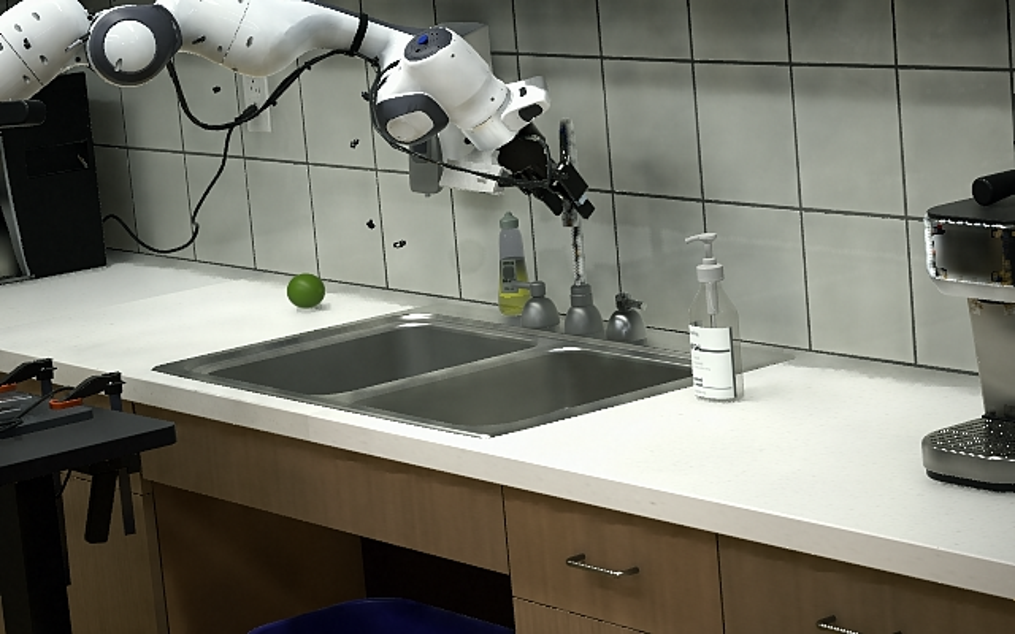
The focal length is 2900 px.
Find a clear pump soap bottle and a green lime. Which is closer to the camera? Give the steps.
Clear pump soap bottle: pixel (716, 371), depth ≈ 377.2 cm
Green lime: pixel (311, 297), depth ≈ 470.1 cm
Depths: 377.2 < 470.1
Answer: clear pump soap bottle
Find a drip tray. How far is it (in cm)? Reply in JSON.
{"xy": [966, 444], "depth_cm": 325.2}
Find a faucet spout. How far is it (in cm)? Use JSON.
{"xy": [579, 279], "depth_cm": 429.1}
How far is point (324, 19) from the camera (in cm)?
398.4
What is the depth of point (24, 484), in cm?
397.1
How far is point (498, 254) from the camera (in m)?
4.579
